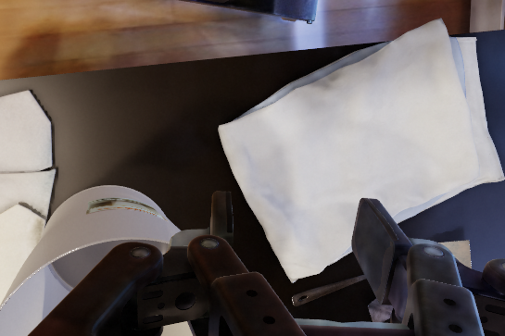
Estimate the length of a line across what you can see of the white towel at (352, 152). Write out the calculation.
Actual size ≈ 38.3 cm
Endpoints: (249, 205), (481, 88)
Size in the image = √((481 − 249)² + (205 − 88)²) = 260 px
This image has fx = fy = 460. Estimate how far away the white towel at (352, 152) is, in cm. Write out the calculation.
Depth = focal length × actual size ÷ size in the image = 460 × 38.3 ÷ 260 = 67.8 cm
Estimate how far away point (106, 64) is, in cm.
124.5
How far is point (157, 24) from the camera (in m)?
1.25
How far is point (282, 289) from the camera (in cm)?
68.0
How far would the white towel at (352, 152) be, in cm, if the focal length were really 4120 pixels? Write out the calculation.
Depth = focal length × actual size ÷ size in the image = 4120 × 38.3 ÷ 260 = 606.9 cm
